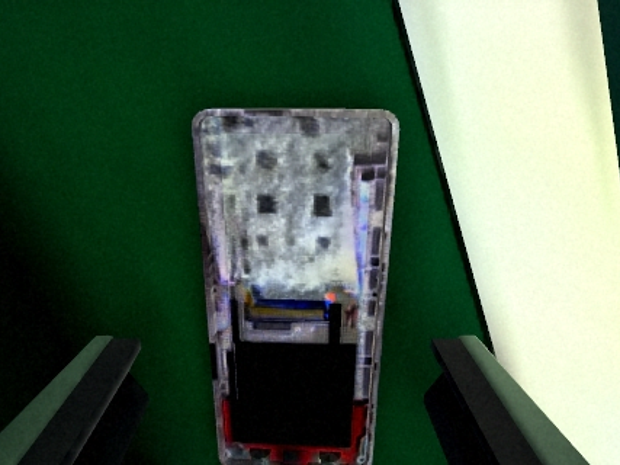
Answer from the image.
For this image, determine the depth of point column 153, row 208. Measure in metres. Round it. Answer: ~0.13 m
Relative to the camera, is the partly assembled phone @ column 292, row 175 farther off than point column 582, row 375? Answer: no
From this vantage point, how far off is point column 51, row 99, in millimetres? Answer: ~121 mm
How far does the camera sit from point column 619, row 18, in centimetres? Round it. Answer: ~11 cm
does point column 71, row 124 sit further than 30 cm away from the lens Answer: no
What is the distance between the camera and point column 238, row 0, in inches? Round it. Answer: ~4 in
